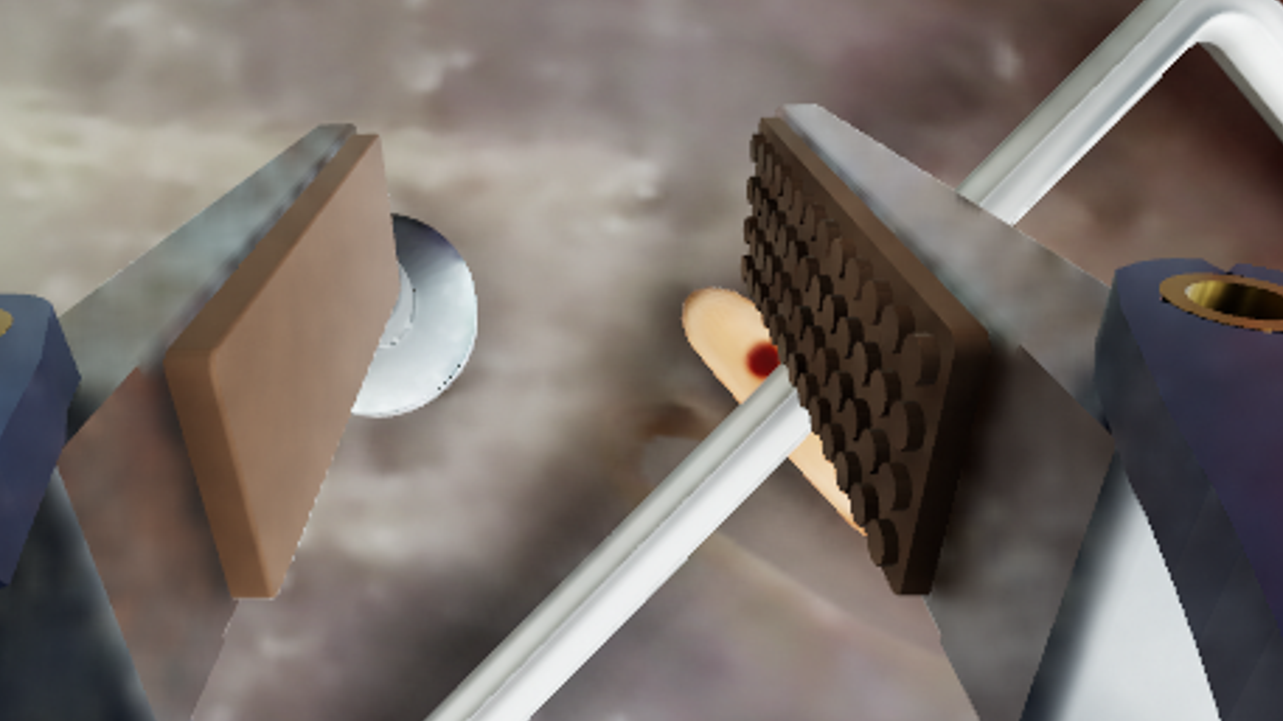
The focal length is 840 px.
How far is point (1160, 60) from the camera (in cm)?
13.5
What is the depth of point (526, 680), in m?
0.121
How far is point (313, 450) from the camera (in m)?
0.068
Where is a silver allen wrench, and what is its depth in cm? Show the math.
Pixel: (529, 663)
Edge pixels: (508, 635), (560, 687)
Size in the image = √((560 − 508)² + (687 − 635)²) = 74 px
Actual size ≈ 1.0 cm
Depth = focal length × actual size ÷ size in the image = 840 × 1.0 ÷ 74 = 11.4 cm
